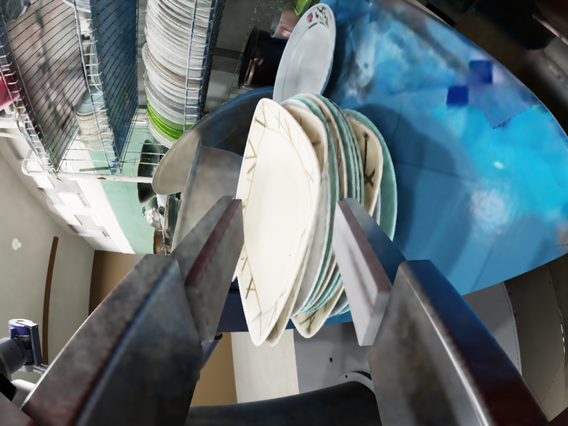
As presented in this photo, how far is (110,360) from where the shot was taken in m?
0.02

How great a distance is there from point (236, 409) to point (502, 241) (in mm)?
361

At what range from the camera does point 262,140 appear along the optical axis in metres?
0.29

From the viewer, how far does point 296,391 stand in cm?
142.2

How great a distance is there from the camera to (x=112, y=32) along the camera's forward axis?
418mm

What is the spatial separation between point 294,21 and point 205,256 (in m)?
0.62

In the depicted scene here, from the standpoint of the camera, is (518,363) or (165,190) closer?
(518,363)

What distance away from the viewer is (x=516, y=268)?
0.10m

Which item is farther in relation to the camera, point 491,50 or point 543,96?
point 491,50

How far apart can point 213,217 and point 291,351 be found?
1770mm

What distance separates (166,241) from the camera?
0.90 metres

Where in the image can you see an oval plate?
(315, 29)

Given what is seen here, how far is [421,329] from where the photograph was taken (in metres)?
0.03

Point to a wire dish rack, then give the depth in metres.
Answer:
(52, 49), 0.420 metres

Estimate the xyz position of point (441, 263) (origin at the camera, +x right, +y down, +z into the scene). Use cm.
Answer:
(11.0, 3.5, 15.1)

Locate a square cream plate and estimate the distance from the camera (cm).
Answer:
[272,157], 27.6 cm

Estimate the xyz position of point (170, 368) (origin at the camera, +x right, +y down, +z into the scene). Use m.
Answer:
(-0.019, 0.026, 0.034)

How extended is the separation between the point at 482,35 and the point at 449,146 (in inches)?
29.47

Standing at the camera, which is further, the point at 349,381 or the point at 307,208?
the point at 349,381

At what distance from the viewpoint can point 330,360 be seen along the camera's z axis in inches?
18.28
